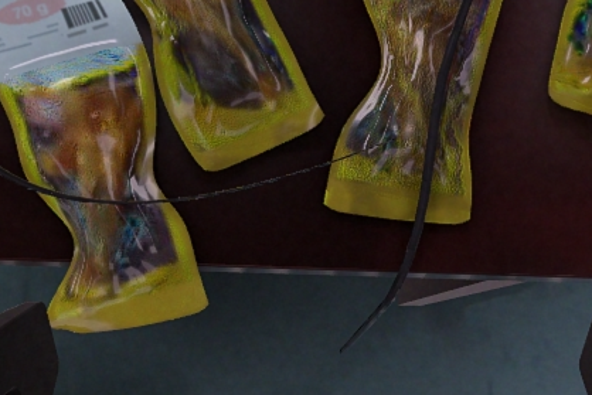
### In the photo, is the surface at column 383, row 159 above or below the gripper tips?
above

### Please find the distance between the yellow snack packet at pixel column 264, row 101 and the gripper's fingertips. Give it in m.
0.220 m

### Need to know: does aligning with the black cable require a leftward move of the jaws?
nope

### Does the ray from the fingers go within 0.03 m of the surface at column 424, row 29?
nope

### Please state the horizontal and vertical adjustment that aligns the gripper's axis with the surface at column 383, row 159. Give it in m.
0.043 m to the right; 0.052 m down

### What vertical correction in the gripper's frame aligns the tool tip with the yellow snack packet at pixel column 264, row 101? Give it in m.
0.029 m down

